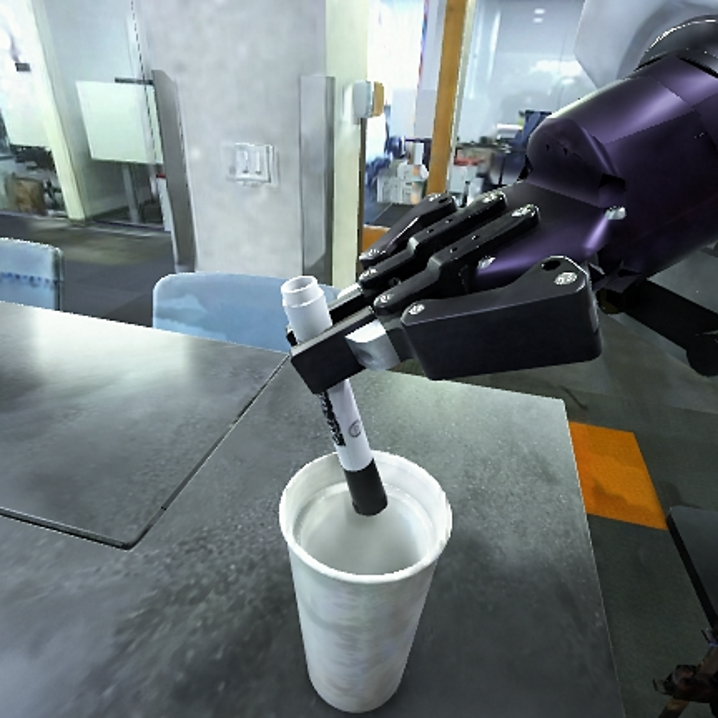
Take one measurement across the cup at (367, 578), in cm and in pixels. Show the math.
Physical span ~ 7.7 cm
Edge pixels: (295, 592), (435, 565)
Span in the image = sqrt((435 - 295)**2 + (592 - 565)**2) = 143 px
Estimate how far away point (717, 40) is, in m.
0.162
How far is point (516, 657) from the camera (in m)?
0.334
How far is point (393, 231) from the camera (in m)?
0.226
